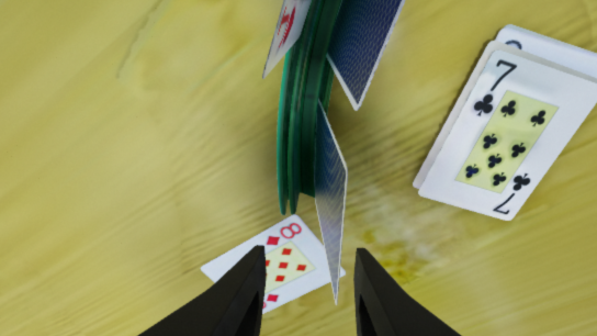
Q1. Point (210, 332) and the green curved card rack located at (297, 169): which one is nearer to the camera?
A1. point (210, 332)

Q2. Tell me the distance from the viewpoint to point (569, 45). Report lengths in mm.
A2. ~169 mm

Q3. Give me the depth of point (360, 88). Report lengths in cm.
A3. ~10.2 cm

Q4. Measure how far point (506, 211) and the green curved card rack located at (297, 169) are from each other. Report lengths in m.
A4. ~0.131 m

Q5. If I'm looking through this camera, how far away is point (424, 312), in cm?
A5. ~7.0 cm

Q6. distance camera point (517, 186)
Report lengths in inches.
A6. ~7.8 in

